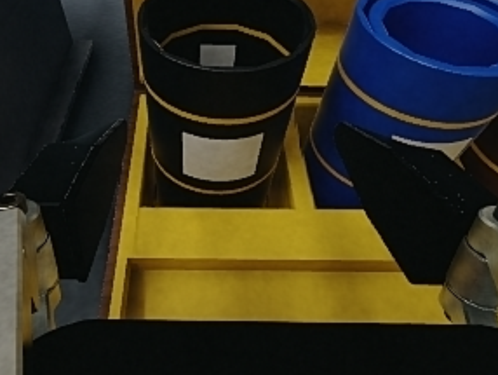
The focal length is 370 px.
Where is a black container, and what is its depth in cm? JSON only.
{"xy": [237, 68], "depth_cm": 11.5}
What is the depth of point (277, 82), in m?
0.12
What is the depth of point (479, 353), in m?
0.04
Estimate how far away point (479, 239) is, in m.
0.07
